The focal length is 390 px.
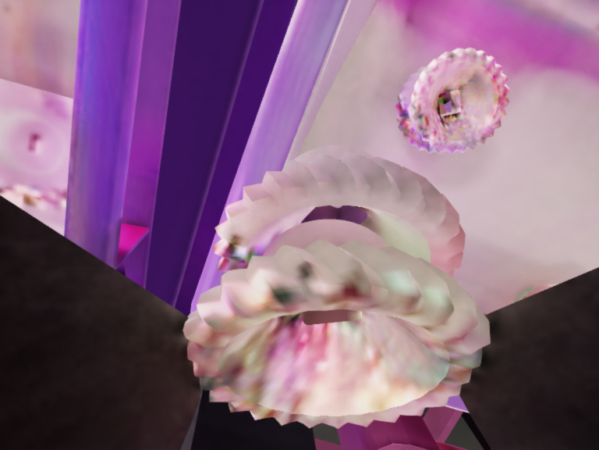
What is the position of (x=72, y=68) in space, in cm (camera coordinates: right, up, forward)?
(-14.6, 10.1, 25.0)

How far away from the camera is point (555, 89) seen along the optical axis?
29.8 centimetres

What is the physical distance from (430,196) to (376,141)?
22.5 centimetres

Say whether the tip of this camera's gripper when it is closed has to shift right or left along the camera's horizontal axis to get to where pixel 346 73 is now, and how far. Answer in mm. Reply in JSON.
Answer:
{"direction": "right", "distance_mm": 25}

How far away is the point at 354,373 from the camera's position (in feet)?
0.308

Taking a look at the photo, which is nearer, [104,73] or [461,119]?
[104,73]

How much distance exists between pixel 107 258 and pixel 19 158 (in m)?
0.122

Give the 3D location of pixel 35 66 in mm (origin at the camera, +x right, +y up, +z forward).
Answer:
(-169, 101, 248)

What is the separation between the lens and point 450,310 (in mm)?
61

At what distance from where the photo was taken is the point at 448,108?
28.0 centimetres

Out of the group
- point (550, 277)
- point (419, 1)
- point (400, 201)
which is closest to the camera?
point (400, 201)

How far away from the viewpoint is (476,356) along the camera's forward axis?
72mm

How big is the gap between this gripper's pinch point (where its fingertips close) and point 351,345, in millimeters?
10

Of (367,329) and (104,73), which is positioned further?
(104,73)

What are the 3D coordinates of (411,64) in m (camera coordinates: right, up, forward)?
(0.081, 0.116, 0.281)

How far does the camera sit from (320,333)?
96 mm

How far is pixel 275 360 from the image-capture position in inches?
3.58

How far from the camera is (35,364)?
34 millimetres

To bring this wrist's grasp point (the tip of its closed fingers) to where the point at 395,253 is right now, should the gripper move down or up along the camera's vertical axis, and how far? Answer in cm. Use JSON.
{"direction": "up", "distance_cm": 2.3}

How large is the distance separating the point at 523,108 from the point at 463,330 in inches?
11.67

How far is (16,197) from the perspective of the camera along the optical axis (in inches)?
9.57

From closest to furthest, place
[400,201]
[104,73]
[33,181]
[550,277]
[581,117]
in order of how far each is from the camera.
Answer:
[400,201], [104,73], [33,181], [581,117], [550,277]

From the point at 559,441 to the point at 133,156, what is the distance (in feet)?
0.852

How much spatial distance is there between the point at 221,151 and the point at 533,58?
24.2 cm

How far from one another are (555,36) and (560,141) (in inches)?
3.11

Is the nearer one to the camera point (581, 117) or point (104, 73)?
point (104, 73)

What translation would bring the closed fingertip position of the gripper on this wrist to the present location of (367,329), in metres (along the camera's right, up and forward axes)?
(0.011, 0.003, 0.004)
